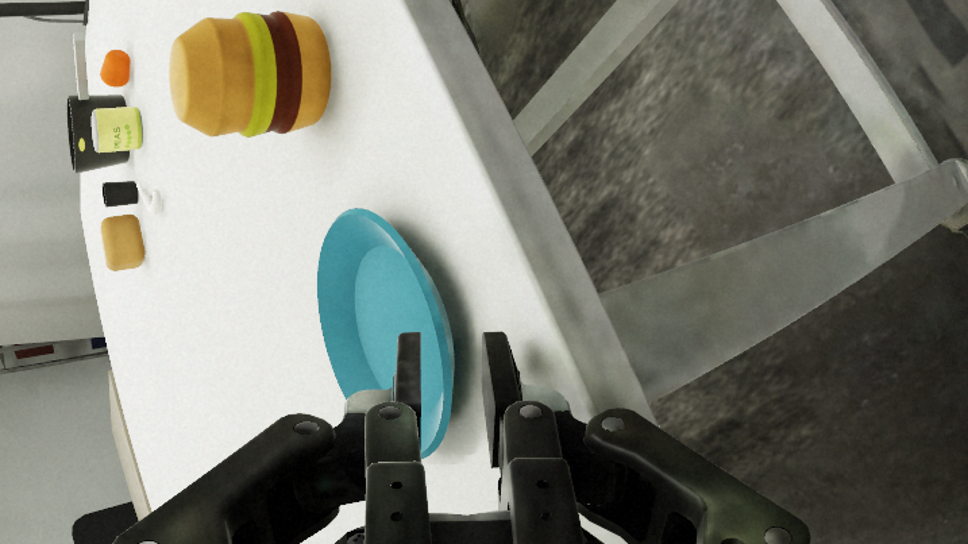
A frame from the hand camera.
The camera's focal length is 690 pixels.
- As seen in the photo, which lies farther from the camera: the toy burger seen at [263, 76] or the toy loaf seen at [130, 255]?
= toy loaf
- How wide does the toy burger seen at [263, 76] measure? Use inches. Leave out the unit.
= 2.6
- How long would a straight line from the green can seen at [119, 123] to the toy loaf seen at [130, 255] be? Use inches. Leave out the unit.
= 6.5
- Please report the distance between the lens and the green can seen at [119, 123]. Use inches. Leave out the unit.
= 26.0
